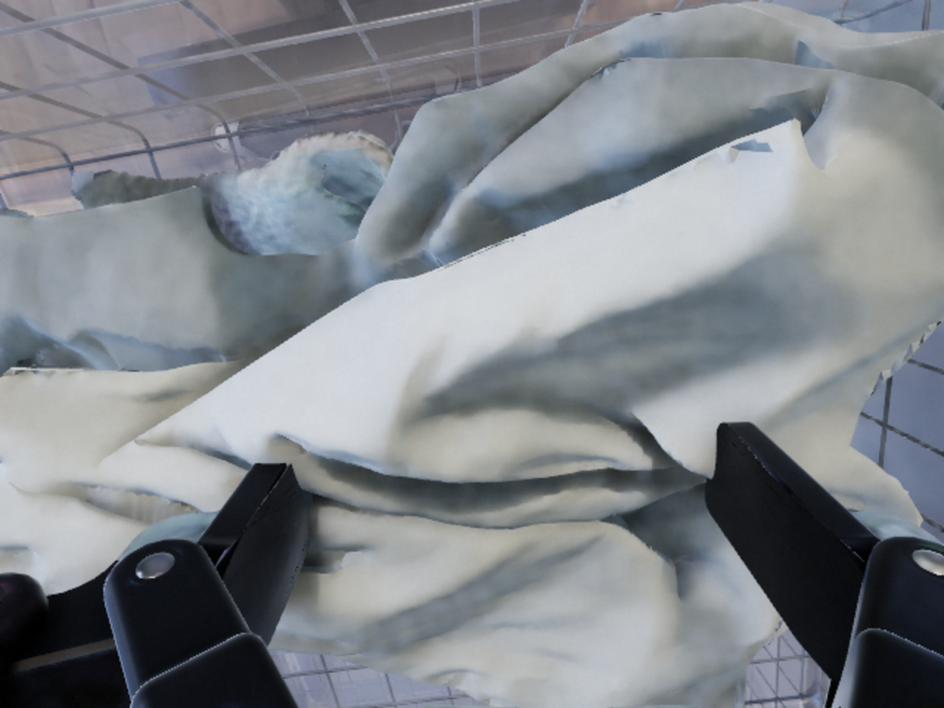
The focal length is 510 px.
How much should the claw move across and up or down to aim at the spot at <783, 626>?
10.0 cm right, 9.2 cm down.
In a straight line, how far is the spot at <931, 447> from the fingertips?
18.7 cm.
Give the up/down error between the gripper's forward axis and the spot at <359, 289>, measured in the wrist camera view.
2.9 cm up.
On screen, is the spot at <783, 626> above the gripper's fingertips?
No.
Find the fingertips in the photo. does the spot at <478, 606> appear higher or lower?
Lower.
